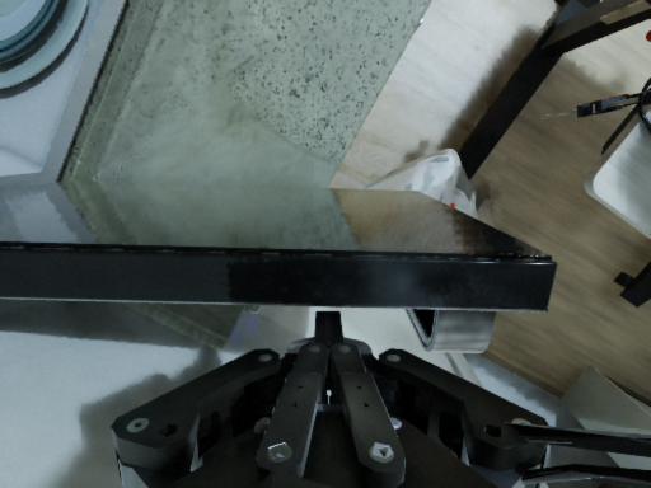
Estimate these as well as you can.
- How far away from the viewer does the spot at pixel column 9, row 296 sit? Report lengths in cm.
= 16.8
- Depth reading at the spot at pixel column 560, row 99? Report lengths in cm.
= 121.1
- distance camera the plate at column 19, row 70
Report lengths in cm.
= 34.5
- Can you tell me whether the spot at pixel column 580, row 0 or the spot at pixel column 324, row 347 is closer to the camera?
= spot at pixel column 324, row 347
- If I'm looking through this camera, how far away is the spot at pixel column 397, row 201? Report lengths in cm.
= 32.3
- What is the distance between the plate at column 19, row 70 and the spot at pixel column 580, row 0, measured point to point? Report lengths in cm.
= 136.7
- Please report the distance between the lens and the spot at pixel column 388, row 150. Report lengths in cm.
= 125.4
